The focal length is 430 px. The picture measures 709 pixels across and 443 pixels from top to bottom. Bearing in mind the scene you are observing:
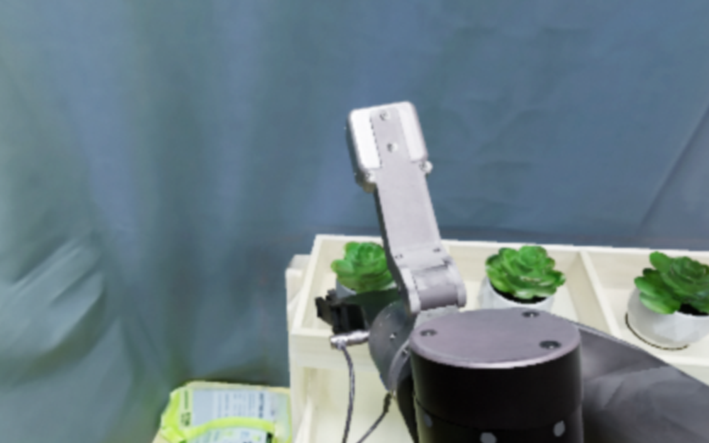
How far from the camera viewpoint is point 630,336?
39.6cm

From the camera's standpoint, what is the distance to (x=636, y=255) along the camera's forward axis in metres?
0.422

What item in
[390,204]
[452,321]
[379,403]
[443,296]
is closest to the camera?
[452,321]

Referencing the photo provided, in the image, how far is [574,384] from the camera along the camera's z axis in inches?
5.25

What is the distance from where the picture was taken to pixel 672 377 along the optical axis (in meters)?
0.179

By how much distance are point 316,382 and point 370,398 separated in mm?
71

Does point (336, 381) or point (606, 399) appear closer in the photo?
point (606, 399)

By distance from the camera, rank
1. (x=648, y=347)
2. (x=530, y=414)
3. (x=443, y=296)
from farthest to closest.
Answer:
(x=648, y=347) > (x=443, y=296) > (x=530, y=414)

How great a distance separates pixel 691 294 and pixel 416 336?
1.024 ft

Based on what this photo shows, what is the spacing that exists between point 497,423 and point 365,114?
0.605 ft

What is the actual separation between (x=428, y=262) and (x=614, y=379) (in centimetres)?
9.6

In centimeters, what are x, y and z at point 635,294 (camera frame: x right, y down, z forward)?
(25.1, 6.7, 39.3)

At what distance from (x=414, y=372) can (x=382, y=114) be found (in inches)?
6.13

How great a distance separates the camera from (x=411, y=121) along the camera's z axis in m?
0.261

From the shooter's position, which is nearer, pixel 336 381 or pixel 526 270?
pixel 526 270

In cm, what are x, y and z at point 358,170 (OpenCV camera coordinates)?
(0.2, -2.8, 25.3)

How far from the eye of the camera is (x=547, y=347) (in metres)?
0.133

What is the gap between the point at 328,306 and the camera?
0.345 m

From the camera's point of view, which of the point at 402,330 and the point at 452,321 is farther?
the point at 402,330

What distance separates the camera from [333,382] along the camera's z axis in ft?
1.615

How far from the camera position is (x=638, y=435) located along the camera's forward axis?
17.3 centimetres

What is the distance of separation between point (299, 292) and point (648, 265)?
0.338 meters

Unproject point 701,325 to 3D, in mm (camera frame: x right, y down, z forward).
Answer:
(281, 85, 356)
